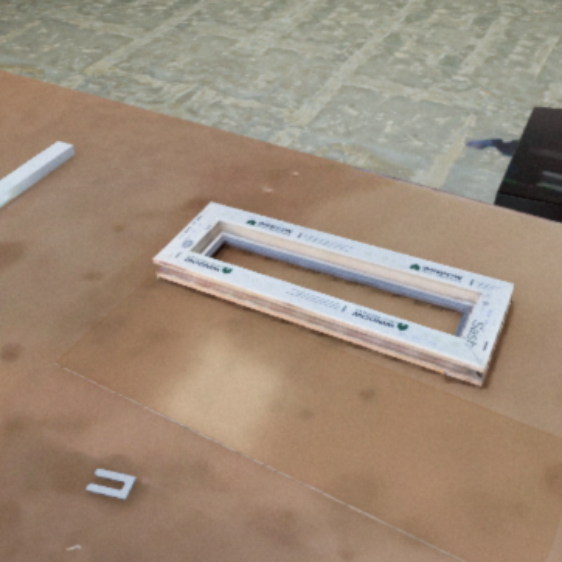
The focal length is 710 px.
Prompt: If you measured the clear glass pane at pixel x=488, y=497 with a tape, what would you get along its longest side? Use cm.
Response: 65.1 centimetres

